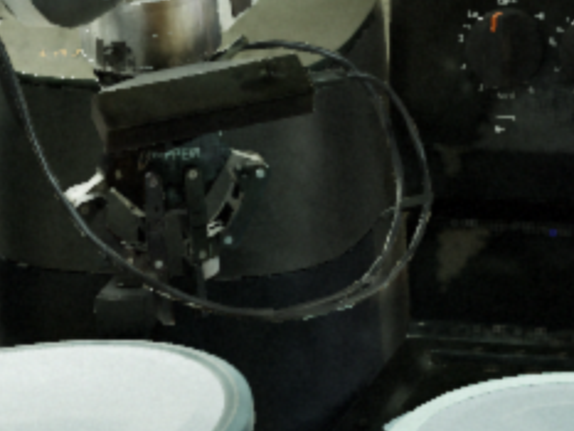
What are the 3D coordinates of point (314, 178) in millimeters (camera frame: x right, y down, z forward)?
(18, -24, 3261)

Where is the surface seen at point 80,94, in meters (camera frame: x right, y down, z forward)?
(-0.136, -0.080, 3.251)

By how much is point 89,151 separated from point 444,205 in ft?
0.909

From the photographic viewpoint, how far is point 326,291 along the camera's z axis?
328.5 cm

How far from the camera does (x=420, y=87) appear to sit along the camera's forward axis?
333.7 centimetres

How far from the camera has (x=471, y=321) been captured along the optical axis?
339.6 centimetres

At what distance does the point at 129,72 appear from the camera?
9.896 feet

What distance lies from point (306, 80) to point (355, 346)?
37.1 centimetres

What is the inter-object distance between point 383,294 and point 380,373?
58mm

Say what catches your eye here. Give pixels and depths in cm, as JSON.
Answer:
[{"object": "lid", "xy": [72, 397], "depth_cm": 309.8}]

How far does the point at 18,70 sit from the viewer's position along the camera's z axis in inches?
128.88

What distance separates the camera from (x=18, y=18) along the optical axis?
2945mm

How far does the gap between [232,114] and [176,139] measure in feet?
0.122

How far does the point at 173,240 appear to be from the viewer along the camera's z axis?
3.263m

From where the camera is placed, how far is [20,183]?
3293mm
